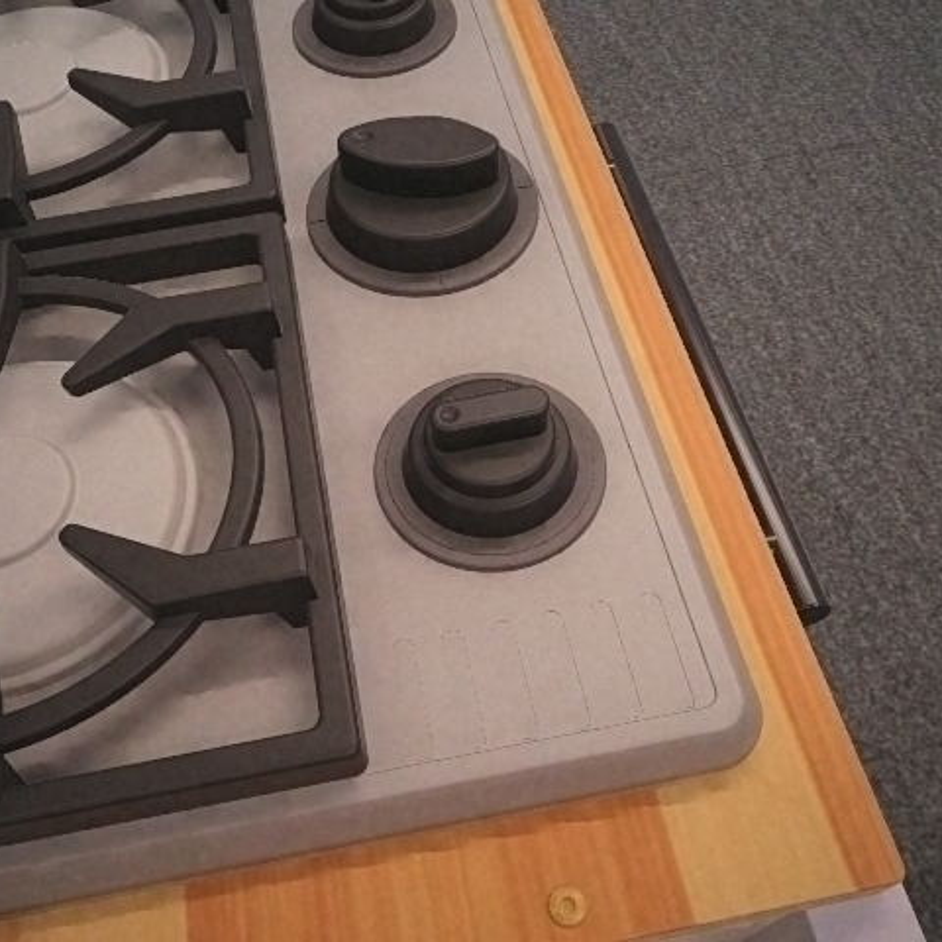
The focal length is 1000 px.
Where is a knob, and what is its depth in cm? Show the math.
Position in the image: (468, 454)
Endpoints: (402, 458), (578, 458)
Apparent size = 578 − 402 = 176 px
True size ≈ 3.5 cm
Distance from the camera = focal length × true size ÷ apparent size = 1000 × 3.5 ÷ 176 = 19.9 cm
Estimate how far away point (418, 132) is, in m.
0.23
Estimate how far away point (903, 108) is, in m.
1.06
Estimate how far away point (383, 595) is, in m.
0.19
